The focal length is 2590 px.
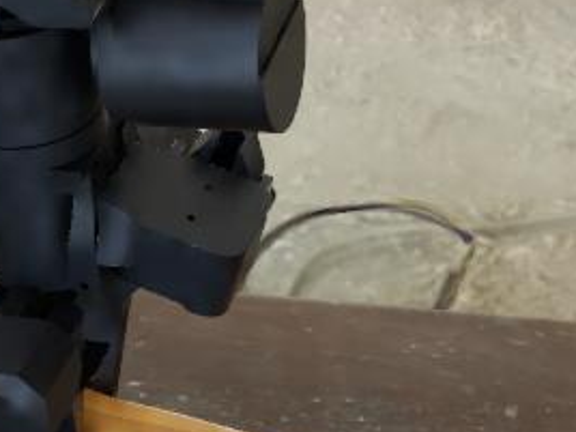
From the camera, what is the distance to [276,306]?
1.302 meters

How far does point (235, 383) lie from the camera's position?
1253mm

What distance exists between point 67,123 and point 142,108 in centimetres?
3.8

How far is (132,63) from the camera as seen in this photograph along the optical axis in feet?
2.953

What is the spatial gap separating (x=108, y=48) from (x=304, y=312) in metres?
0.419

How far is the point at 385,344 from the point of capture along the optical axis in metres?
1.286

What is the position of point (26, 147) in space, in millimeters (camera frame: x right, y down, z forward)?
(-94, -25, 934)

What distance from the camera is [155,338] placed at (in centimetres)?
127.5

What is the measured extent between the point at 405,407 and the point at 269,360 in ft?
0.233

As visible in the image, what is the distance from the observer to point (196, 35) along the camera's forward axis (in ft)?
2.929

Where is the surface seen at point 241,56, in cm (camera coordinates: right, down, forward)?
(-1.6, -5.4, 88.9)

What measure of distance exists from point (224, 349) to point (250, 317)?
0.029 meters

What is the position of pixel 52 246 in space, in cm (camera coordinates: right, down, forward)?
(-8.7, 1.1, 95.8)

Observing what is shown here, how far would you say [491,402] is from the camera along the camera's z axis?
1.258 m

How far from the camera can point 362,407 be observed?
124.8cm

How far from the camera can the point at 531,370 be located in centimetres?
128.0
